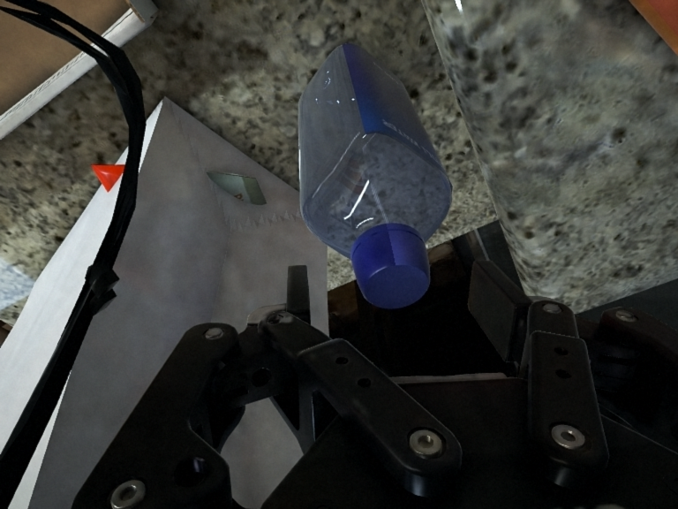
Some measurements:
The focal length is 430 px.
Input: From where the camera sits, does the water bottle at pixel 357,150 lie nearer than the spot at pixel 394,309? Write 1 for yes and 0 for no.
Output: 1
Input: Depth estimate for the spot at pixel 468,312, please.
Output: 164.9 cm
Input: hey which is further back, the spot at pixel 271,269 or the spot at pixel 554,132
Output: the spot at pixel 271,269
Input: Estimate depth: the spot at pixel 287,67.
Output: 28.4 cm
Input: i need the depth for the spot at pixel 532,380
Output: 9.0 cm
